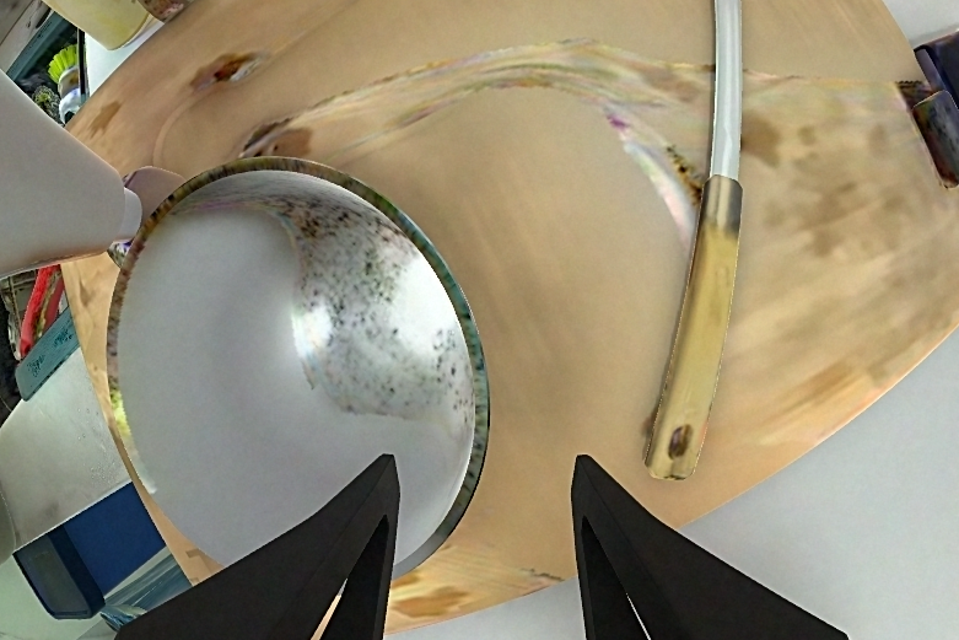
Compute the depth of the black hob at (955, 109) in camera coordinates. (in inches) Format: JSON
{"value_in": 5.9}
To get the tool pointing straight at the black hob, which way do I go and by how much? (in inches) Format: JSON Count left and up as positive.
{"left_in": -11.6, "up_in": 5.2}
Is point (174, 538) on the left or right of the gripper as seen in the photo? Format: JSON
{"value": "left"}
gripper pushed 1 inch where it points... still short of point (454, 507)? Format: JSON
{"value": false}
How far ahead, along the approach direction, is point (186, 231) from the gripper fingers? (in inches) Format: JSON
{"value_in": 2.9}
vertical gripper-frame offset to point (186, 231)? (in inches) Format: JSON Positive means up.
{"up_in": 1.8}
